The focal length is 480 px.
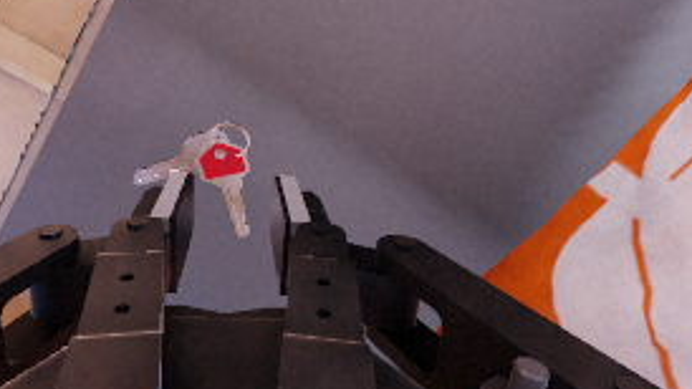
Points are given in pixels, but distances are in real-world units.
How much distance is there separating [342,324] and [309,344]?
10 millimetres

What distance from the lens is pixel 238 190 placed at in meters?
0.218

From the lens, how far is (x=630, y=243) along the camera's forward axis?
0.203 meters

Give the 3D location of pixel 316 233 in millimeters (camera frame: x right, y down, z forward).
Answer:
(-8, 9, 114)

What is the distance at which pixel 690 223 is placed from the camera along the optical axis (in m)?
0.194

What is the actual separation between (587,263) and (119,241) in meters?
0.179

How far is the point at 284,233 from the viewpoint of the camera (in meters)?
0.123

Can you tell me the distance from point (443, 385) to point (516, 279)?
0.457ft

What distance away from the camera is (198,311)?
84 millimetres

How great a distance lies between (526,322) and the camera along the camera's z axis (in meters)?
0.094

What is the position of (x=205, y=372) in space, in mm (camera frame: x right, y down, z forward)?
(-22, 26, 70)

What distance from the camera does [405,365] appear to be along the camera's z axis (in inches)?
4.37

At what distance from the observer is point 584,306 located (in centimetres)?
20.2
